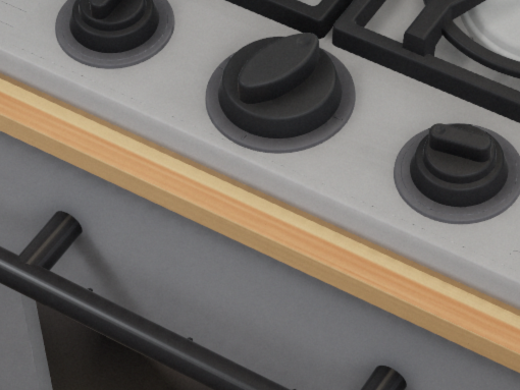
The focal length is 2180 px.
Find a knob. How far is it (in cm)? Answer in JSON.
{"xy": [294, 81], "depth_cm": 83.4}
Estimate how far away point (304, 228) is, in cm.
82.2
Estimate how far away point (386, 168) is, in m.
0.82
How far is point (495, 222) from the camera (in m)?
0.80
